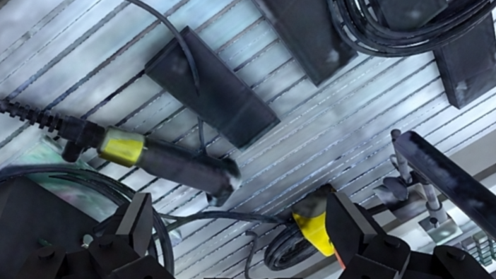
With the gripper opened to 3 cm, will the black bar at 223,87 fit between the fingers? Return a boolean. False
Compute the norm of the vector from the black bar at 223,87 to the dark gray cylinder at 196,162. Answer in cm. 9.1 cm
